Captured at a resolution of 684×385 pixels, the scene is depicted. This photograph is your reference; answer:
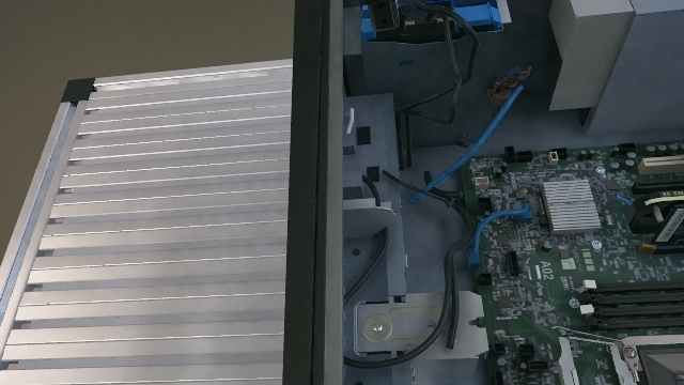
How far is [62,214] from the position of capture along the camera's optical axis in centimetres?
60.3

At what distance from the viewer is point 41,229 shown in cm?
59.5

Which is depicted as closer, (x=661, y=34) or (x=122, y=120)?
(x=661, y=34)

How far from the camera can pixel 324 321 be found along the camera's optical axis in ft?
1.041

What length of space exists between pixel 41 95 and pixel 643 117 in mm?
2006

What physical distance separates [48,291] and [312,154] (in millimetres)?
357

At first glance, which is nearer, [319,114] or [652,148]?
[319,114]

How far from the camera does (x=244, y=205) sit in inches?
22.70

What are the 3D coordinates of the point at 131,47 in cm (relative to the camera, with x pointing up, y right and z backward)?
(54.8, -79.5, -200.6)

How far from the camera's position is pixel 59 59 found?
2.028 metres

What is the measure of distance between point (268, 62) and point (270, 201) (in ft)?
0.691

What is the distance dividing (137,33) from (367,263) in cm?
194.7

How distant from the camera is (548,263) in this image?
1.549ft

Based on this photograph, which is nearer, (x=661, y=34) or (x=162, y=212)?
(x=661, y=34)

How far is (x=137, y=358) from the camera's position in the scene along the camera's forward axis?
50.2 cm

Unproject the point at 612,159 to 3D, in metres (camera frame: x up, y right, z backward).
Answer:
(0.032, 0.265, -0.518)

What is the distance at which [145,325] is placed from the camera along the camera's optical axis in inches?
20.37
